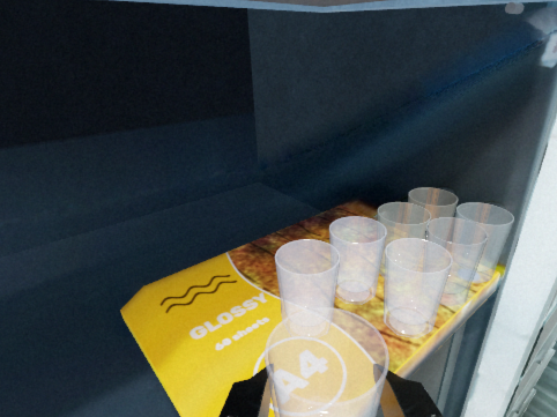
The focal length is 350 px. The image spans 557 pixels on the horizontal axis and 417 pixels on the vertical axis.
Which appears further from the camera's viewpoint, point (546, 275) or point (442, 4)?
point (546, 275)

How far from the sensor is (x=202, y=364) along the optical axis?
0.267 metres

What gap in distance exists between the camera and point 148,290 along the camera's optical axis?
1.158ft

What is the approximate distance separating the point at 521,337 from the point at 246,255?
335 millimetres

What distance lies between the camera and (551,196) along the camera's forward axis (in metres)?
0.317

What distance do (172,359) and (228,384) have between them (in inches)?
2.31

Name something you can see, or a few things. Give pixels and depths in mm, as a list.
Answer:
- clear glass (321, 366): 176 mm

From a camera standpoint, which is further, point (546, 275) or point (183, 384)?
point (546, 275)

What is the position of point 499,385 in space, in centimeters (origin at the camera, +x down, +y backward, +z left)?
(23.0, -42.2, -28.7)

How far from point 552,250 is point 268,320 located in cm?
29.3

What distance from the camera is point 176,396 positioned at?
0.853 feet

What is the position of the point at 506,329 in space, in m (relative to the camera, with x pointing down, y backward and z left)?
(0.147, -0.393, -0.275)

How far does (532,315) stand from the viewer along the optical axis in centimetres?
36.4

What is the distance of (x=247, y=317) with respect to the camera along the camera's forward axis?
310 mm

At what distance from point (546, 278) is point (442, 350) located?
0.444 ft

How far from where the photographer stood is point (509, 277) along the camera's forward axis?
0.373m

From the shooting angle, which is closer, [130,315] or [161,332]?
[161,332]

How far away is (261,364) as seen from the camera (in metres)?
0.263
